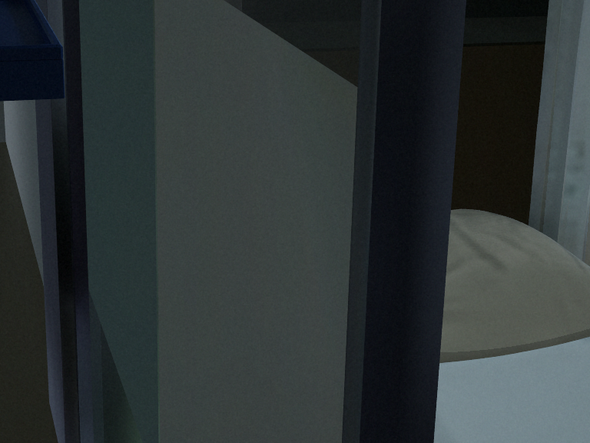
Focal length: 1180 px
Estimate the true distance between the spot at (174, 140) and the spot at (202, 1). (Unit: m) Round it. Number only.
0.3

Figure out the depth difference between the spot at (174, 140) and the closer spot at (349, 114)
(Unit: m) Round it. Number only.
0.8

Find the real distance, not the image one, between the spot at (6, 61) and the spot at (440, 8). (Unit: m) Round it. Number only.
0.4

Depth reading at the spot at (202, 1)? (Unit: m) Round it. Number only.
1.6

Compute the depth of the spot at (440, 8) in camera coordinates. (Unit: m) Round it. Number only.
0.9

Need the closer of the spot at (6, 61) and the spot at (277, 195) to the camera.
spot at (6, 61)

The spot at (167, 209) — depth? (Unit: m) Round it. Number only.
2.0

